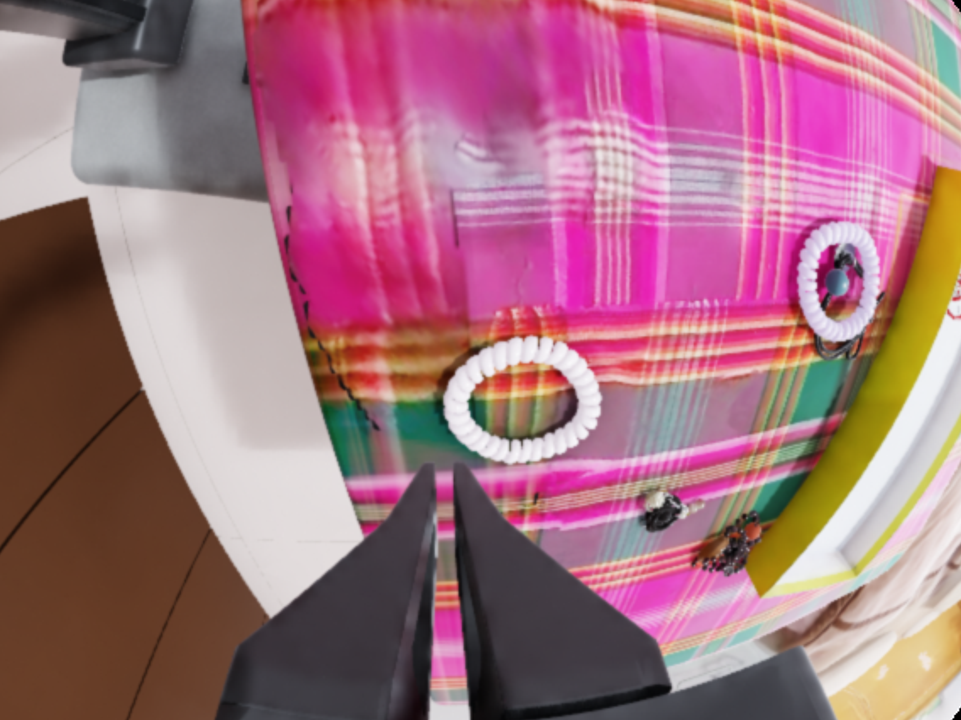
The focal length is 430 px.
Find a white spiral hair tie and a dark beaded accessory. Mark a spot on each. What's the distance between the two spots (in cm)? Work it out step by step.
White spiral hair tie: at (577, 370), depth ≈ 14.7 cm
Dark beaded accessory: at (735, 553), depth ≈ 19.7 cm
Gap in the image plane ≈ 16.9 cm
Depth gap = 19.7 - 14.7 = 5.0 cm
Total distance = sqrt(gap in the image plane^2 + depth gap^2) = sqrt(16.9^2 + 5.0^2) = 17.6 cm
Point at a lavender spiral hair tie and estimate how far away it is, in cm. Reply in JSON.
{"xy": [841, 234], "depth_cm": 11.8}
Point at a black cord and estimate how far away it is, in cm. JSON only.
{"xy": [840, 279], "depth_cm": 12.6}
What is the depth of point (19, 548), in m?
0.353
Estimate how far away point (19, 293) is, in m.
0.410
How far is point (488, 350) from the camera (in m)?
0.147
